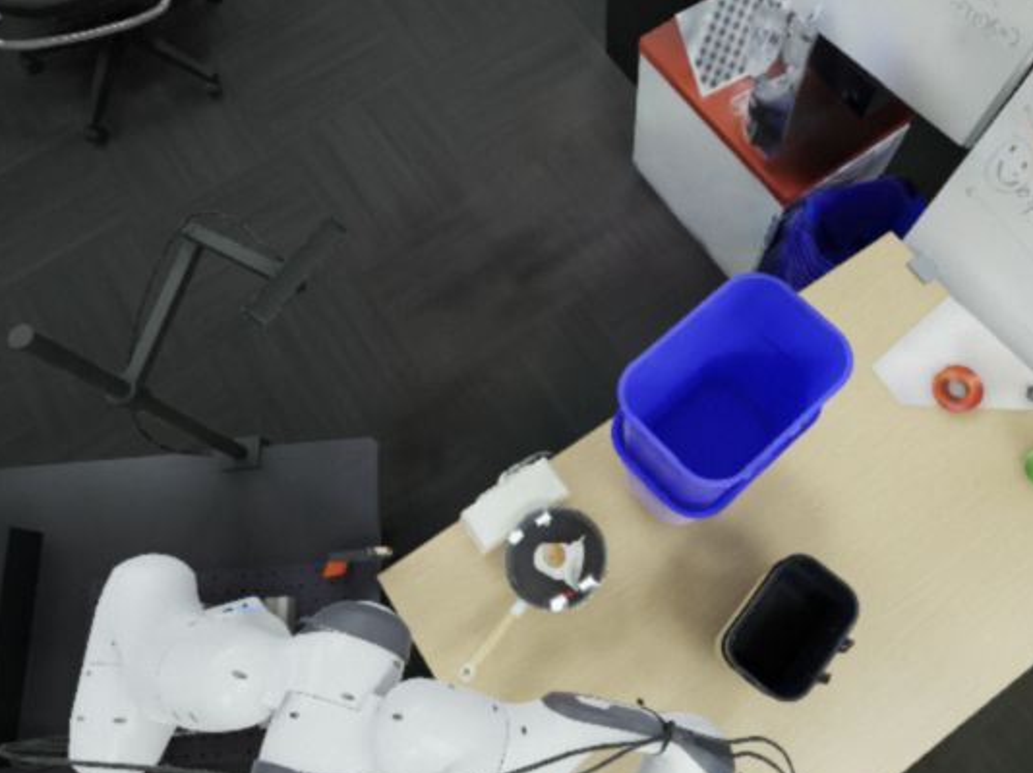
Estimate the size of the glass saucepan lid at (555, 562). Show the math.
Physical size ≈ 16.9 cm
Edge pixels: (555, 504), (555, 612)
Size in pixels = 612 − 504 = 108 px
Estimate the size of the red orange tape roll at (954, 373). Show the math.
Physical size ≈ 8.3 cm
Edge pixels: (940, 371), (974, 405)
Size in pixels = √((974 − 940)² + (405 − 371)²) = 48 px
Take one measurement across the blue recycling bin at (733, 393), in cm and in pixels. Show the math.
Physical size ≈ 20.0 cm
Edge pixels: (672, 328), (780, 444)
Size in pixels = √((780 − 672)² + (444 − 328)²) = 158 px
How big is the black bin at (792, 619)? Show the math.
Physical size ≈ 19.2 cm
Edge pixels: (758, 686), (837, 576)
Size in pixels = √((837 − 758)² + (686 − 576)²) = 135 px
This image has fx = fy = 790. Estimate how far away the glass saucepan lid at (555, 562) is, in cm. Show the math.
Depth = focal length × physical size ÷ size in pixels = 790 × 16.9 ÷ 108 = 123.6 cm
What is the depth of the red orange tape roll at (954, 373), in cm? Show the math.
Depth = focal length × physical size ÷ size in pixels = 790 × 8.3 ÷ 48 = 136.6 cm
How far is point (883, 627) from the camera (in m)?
1.318
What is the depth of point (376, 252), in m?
2.397
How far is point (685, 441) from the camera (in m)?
1.291
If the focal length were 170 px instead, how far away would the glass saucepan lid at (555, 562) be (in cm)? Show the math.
Depth = focal length × physical size ÷ size in pixels = 170 × 16.9 ÷ 108 = 26.6 cm
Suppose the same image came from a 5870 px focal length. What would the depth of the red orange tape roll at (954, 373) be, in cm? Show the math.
Depth = focal length × physical size ÷ size in pixels = 5870 × 8.3 ÷ 48 = 1015.0 cm
